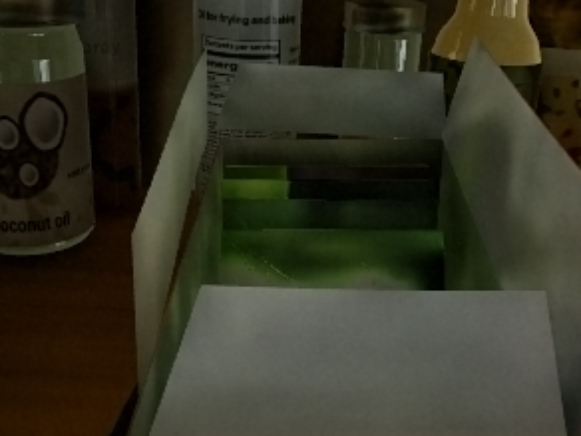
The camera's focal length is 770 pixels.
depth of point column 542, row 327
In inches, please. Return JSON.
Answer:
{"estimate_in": 4.8}
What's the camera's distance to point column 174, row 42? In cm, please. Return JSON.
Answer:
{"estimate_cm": 48.5}
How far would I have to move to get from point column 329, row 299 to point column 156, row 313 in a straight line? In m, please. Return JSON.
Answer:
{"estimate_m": 0.033}
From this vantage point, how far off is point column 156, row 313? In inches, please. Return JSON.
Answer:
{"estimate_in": 5.4}
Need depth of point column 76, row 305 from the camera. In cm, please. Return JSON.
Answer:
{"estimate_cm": 37.1}
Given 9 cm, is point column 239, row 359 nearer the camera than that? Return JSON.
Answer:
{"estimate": false}
